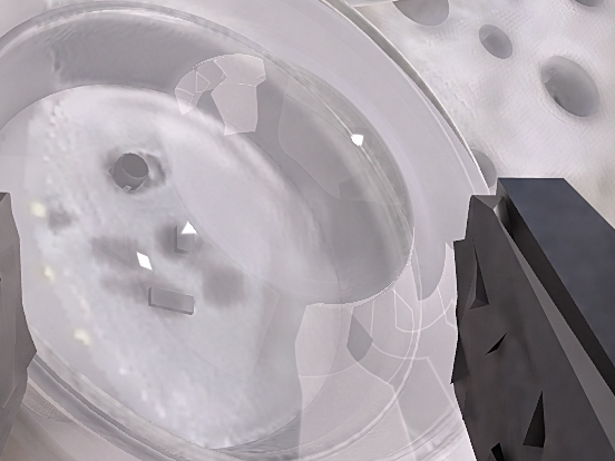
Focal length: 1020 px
Hey, which is nearer the camera, point column 468, row 253 or point column 534, row 22? -> Point column 468, row 253
Say how far point column 534, row 22 is from point column 602, row 8. -> 4.5 cm
closer one? point column 613, row 298 / point column 602, row 8 -> Point column 613, row 298
